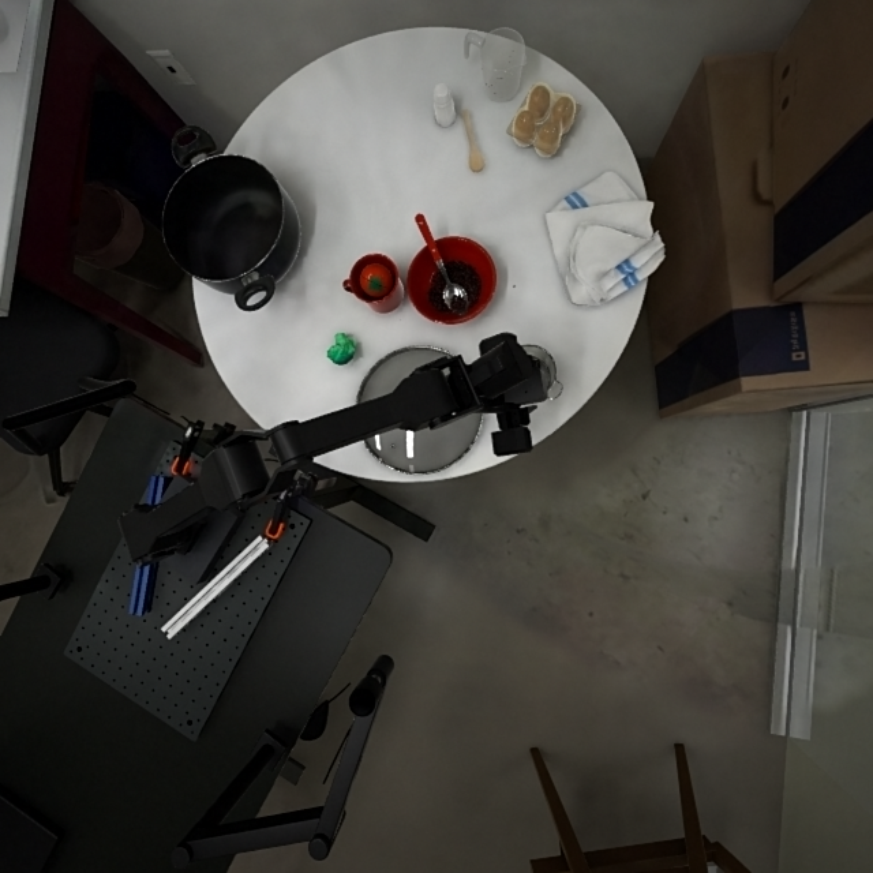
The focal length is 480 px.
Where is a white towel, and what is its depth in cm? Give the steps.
Position in the image: (603, 227)
Edge pixels: (574, 192), (632, 286)
Size in the image = sqrt((632 - 574)^2 + (286 - 192)^2) = 110 px
Real size: about 20.6 cm
Depth = focal length * real size / size in the image = 480 * 20.6 / 110 = 89.9 cm
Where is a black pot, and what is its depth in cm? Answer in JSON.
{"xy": [217, 229], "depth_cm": 100.3}
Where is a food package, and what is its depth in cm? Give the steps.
Position in the image: (546, 126)
Edge pixels: (520, 106), (567, 133)
Size in the image = sqrt((567 - 520)^2 + (133 - 106)^2) = 54 px
Real size: about 9.7 cm
Depth = focal length * real size / size in the image = 480 * 9.7 / 54 = 86.2 cm
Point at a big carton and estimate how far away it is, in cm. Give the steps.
Position in the image: (709, 165)
Edge pixels: (734, 54), (771, 410)
Size in the image = sqrt((771 - 734)^2 + (410 - 54)^2) = 358 px
Real size: about 81.4 cm
Depth = focal length * real size / size in the image = 480 * 81.4 / 358 = 109.1 cm
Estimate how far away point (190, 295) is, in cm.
184.2
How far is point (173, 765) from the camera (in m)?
0.891
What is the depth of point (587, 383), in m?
0.885
